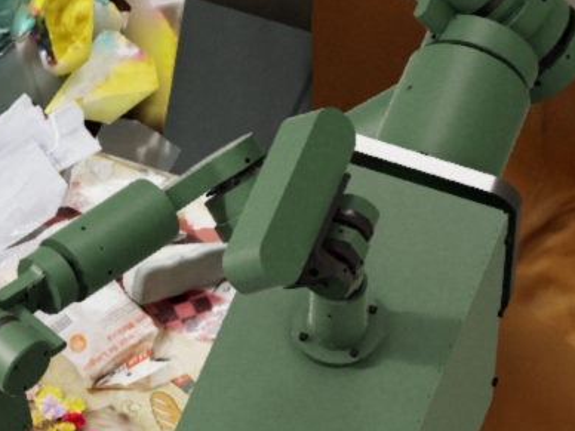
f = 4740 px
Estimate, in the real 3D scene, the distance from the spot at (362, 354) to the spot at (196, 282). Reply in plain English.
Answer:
About 86 cm apart.
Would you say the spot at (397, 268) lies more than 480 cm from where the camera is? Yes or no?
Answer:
No.
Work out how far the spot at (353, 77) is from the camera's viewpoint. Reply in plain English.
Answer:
Close to 544 cm.
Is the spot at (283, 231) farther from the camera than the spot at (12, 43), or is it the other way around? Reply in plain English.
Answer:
I'd go with the spot at (12, 43).
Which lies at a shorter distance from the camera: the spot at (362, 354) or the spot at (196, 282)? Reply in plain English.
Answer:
The spot at (362, 354) is nearer.
